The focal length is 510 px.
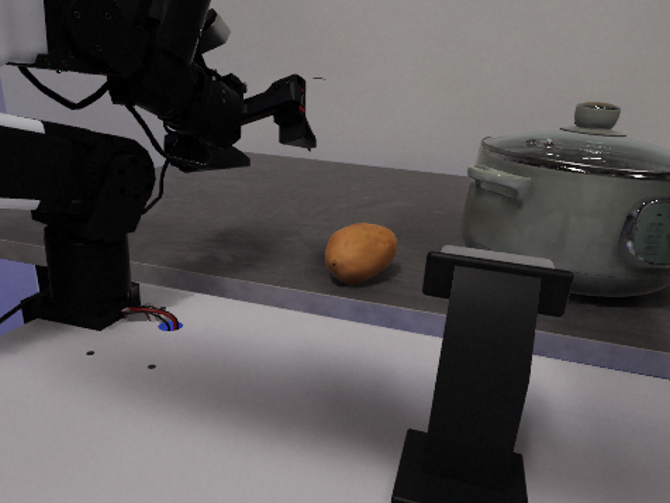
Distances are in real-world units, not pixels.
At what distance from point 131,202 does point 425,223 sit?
49.2 cm

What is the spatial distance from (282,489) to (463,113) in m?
1.049

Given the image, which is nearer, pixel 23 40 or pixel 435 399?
pixel 435 399

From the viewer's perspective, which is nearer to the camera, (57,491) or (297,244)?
(57,491)

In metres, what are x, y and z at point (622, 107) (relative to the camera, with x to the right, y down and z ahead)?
(0.596, -0.295, 1.073)

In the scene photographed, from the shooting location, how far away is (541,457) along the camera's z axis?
28.8cm

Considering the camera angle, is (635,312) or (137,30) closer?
(137,30)

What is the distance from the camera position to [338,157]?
4.126 ft

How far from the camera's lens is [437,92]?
1156 mm

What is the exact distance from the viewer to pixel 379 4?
3.719ft

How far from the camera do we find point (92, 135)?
0.364 metres

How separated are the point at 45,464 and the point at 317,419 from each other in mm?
148

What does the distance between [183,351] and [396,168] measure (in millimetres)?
933

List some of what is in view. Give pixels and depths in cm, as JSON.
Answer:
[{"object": "clear glass lid", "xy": [598, 120], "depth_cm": 55.8}, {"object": "orange brown potato", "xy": [370, 257], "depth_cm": 52.2}, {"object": "grey green electric pot", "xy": [652, 240], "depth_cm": 48.3}]

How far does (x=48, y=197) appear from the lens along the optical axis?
349 mm

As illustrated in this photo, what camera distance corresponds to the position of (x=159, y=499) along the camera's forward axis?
237 millimetres

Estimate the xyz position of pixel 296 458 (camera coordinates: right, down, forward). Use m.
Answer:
(-0.021, 0.114, 0.272)

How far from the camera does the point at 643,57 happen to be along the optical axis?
1038mm
